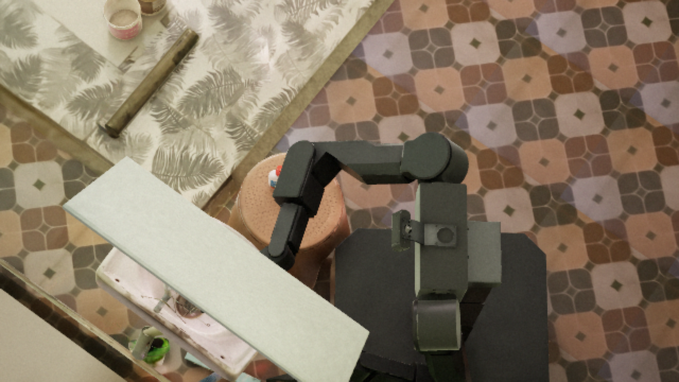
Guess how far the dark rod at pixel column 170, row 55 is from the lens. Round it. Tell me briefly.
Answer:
Approximately 5.6m.
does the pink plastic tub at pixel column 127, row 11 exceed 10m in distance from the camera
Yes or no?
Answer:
no
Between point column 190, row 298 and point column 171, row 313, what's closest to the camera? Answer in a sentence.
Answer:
The closer one is point column 190, row 298.
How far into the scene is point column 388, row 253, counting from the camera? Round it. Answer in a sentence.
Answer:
Its depth is about 5.3m.
